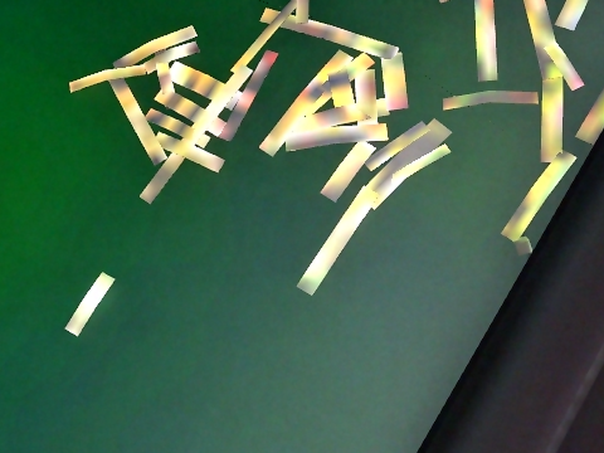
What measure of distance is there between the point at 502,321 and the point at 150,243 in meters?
0.07

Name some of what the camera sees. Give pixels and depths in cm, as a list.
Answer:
- cream scraps (313, 96): 16.5 cm
- pale scrap (74, 329): 15.5 cm

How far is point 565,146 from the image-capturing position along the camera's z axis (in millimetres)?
159

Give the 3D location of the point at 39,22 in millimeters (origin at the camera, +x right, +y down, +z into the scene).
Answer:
(-53, -41, 181)

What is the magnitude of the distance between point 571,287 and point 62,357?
85mm

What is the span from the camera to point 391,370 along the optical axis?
14.8cm

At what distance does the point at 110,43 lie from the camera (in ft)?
0.58

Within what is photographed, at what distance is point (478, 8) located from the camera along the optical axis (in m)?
0.17

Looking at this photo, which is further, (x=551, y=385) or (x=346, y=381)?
(x=346, y=381)

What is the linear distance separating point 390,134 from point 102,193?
5.4cm

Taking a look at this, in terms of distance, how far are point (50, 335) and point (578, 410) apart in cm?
8.8

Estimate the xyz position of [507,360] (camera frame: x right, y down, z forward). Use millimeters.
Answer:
(27, 18, 120)

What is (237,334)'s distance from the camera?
0.503 ft

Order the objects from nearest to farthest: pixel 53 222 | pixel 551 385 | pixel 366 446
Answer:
pixel 551 385
pixel 366 446
pixel 53 222

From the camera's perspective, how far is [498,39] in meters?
0.17

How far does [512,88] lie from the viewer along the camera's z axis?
0.539 feet

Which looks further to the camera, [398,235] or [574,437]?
[398,235]

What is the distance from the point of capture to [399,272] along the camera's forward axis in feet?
0.51
